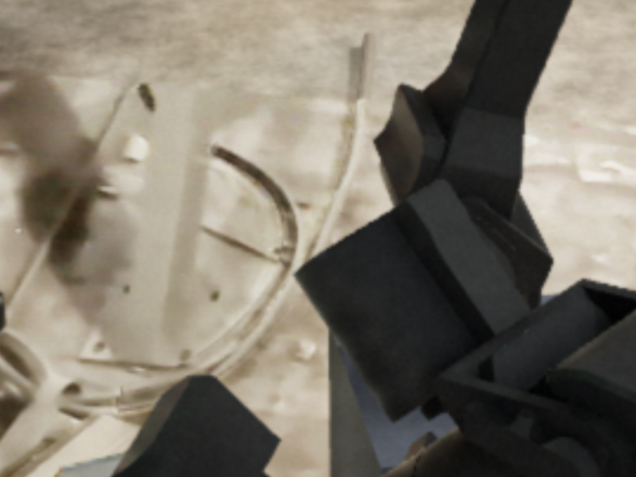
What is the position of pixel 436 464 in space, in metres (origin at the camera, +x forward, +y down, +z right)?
(0.864, 0.075, 0.039)

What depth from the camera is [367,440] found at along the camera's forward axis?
1404 mm

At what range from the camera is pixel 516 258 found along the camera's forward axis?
1.349m

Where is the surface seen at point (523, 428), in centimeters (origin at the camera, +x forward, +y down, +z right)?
(79.4, 5.8, 6.3)

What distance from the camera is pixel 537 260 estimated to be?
4.445ft

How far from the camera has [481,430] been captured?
2.643 feet

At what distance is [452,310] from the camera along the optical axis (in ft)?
2.769

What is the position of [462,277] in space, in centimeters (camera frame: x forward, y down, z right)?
(83.8, 1.3, 4.7)

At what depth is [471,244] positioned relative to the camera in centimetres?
84.6

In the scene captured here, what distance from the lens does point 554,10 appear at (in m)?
1.301

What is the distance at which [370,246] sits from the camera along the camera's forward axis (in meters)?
0.845

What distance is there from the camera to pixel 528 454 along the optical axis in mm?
795
